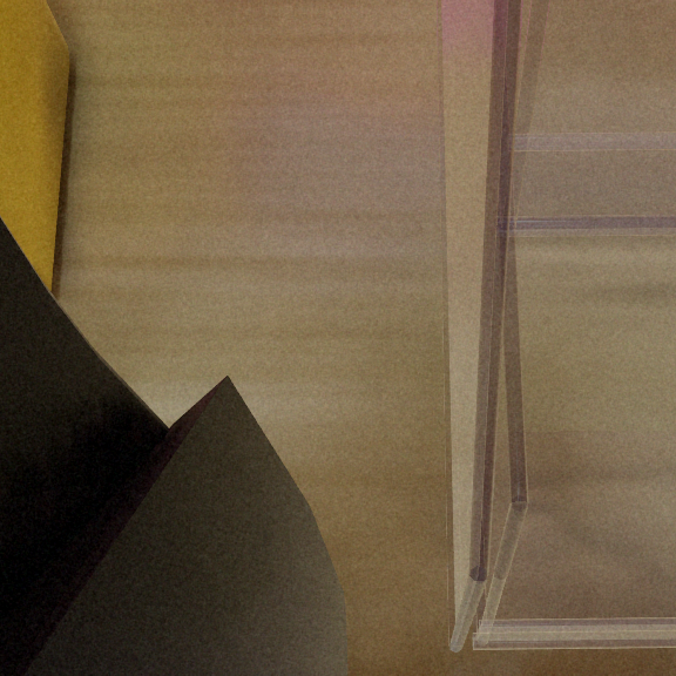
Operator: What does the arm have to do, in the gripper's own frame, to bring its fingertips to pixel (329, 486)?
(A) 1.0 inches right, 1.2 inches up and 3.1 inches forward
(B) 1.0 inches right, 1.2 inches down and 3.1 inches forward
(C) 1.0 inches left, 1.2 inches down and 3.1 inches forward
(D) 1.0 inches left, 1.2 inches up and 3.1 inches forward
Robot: C
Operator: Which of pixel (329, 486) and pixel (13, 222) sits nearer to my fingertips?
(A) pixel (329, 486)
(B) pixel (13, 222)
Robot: A
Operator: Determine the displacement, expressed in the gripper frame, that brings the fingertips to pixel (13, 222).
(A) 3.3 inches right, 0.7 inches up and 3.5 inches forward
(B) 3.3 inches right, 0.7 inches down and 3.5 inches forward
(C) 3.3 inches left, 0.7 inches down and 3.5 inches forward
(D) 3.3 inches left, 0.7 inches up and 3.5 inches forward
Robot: D
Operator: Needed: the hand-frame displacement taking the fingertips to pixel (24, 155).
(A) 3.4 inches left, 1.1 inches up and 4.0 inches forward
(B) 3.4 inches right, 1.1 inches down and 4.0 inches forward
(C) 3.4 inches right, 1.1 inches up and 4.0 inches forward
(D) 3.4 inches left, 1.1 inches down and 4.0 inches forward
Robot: A
